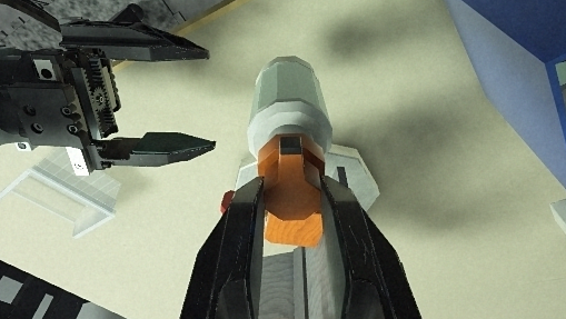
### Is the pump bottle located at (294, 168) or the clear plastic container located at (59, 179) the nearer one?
pump bottle

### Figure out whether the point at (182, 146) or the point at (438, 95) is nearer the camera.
point at (182, 146)

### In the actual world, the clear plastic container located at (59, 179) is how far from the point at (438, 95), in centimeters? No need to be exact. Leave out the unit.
36

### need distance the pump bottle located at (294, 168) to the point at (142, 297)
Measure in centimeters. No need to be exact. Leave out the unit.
63

